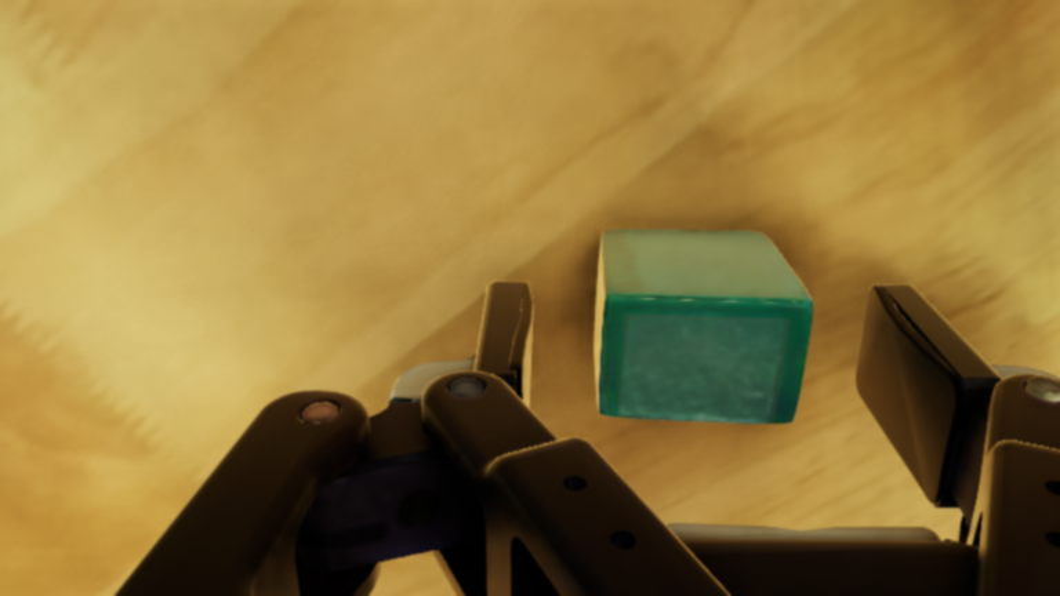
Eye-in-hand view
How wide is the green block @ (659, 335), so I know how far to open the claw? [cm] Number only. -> 3.5
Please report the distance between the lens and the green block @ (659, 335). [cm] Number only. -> 14.8
